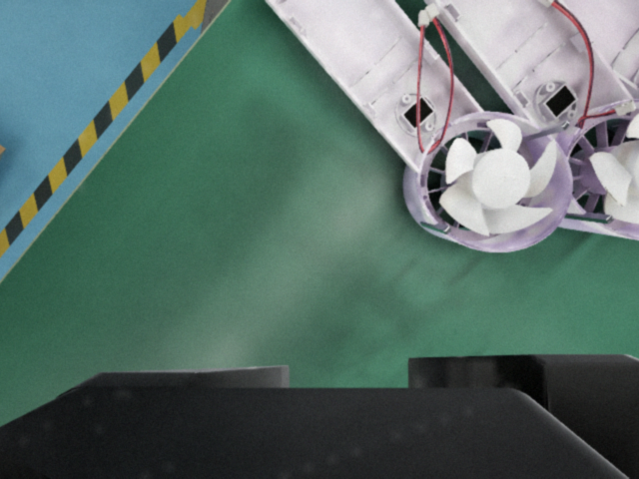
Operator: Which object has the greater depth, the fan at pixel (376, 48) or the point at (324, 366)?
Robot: The point at (324, 366), I'd say.
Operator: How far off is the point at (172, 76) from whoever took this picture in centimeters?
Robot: About 17 cm from the camera.
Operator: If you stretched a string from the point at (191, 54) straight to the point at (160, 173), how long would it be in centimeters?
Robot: Looks like 7 cm.
